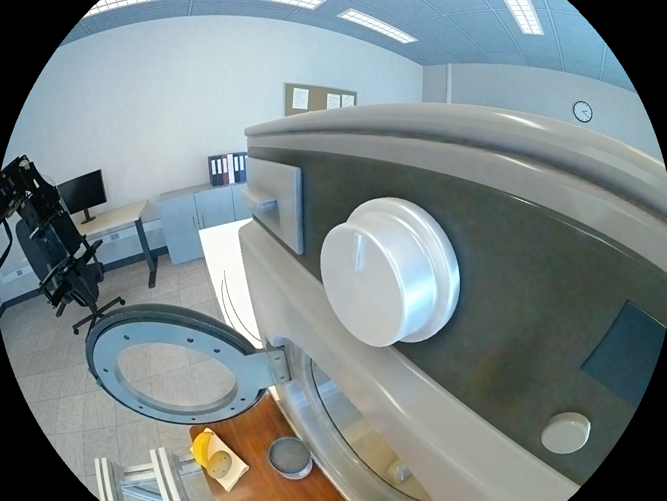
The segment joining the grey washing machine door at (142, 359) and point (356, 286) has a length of 280mm.
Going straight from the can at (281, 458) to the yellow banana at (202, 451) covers 159mm.
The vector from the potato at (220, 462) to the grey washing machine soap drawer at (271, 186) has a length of 434mm.
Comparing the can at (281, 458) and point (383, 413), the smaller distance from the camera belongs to point (383, 413).
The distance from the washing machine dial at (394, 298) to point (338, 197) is 54mm.
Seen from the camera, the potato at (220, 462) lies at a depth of 247mm.
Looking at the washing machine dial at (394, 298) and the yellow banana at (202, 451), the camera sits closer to the washing machine dial.
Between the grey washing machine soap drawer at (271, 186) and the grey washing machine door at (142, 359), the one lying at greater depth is the grey washing machine door.
